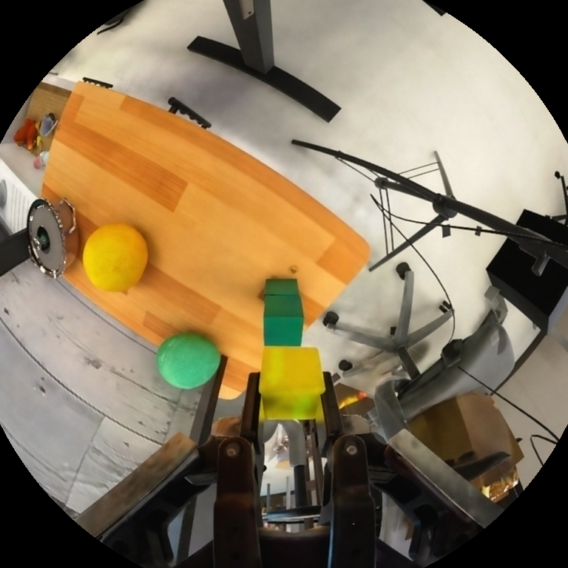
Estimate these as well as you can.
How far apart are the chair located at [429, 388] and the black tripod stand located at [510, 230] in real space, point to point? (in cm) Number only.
46.7
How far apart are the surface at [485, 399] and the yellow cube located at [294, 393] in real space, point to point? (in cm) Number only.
80.0
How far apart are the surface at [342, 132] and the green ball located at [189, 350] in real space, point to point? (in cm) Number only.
75.7
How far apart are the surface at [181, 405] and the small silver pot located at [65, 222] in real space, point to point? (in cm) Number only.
24.7
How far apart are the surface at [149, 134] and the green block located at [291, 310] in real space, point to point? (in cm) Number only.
19.8
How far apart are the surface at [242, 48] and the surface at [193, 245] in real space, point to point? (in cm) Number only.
63.2
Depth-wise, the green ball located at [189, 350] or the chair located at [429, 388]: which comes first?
green ball
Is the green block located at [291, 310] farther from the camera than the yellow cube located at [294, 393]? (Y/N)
Y
